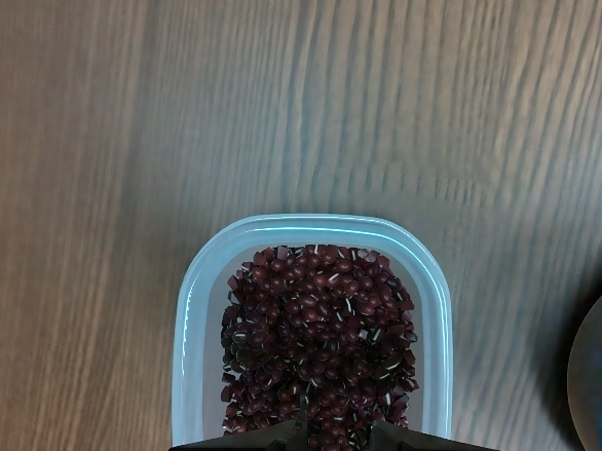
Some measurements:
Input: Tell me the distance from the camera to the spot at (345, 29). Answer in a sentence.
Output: The depth is 9.5 inches.
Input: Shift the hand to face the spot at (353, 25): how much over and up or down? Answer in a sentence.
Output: Move 0.4 inches to the right and 7.5 inches up to align with the spot at (353, 25).
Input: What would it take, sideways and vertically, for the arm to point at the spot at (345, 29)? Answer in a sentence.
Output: I'd say 0.2 inches to the right and 7.4 inches up.
